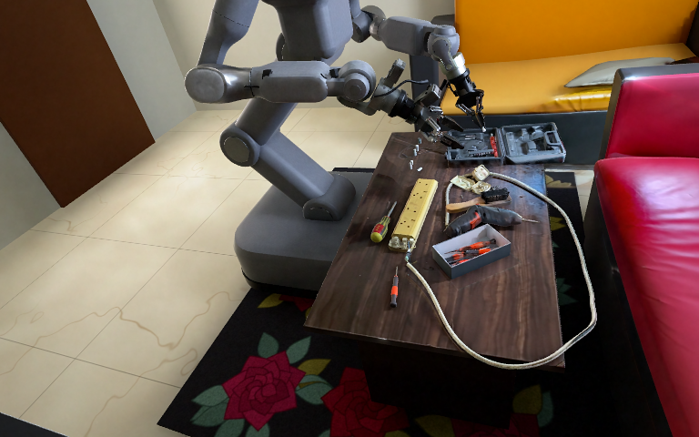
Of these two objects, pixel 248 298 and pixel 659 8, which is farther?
pixel 659 8

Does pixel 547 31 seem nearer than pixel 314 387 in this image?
No

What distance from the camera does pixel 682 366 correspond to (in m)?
0.755

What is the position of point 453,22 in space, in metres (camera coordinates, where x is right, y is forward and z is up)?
(0.575, 2.300, 1.082)

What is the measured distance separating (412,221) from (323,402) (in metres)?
0.620

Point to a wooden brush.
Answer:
(485, 198)

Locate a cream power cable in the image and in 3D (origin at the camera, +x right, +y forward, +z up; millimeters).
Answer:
(591,290), at (508, 875, -152)

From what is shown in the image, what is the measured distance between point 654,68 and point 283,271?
4.335 ft

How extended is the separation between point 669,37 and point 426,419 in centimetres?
213.4

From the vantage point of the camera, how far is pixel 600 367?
1.200 metres

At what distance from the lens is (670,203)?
3.546ft

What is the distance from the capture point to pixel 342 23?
3.841 feet

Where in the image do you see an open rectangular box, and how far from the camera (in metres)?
(491, 258), 0.951 metres

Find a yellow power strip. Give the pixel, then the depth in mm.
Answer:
[393,243], 1059 mm

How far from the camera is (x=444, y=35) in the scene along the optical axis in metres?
1.217

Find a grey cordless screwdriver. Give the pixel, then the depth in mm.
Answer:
[499, 216], 1035 mm

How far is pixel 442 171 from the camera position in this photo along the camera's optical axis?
130.8 centimetres

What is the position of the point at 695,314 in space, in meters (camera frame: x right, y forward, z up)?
(0.683, 0.822, -0.189)

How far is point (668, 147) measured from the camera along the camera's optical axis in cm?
124.9

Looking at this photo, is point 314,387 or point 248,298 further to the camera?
point 248,298

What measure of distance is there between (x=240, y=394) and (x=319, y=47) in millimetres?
1071

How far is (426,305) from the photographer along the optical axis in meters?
0.895
